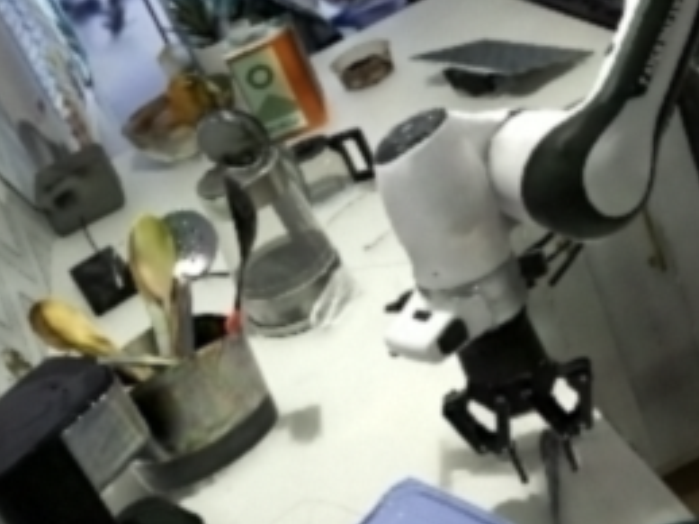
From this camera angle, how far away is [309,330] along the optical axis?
1.395m

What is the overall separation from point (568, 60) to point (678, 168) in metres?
0.268

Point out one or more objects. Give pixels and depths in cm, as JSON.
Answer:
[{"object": "coffee maker", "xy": [28, 471], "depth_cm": 89.7}, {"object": "dark grey slab", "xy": [481, 76], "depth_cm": 178.2}, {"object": "box", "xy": [276, 87], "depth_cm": 200.1}]

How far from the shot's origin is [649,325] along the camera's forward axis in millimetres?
1911

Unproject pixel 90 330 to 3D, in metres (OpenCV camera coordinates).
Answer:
(-0.317, 0.084, 1.213)

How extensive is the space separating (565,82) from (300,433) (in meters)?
0.857

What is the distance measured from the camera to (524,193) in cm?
80.2

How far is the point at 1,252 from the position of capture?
1.684 meters

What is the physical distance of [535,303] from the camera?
72.05 inches

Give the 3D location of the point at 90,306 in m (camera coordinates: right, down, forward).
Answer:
(-0.442, 0.076, 1.691)

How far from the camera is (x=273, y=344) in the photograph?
140.2 centimetres

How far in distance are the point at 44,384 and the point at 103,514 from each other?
0.143 metres

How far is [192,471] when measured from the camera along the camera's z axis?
46.84 inches

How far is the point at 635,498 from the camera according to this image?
0.934 metres
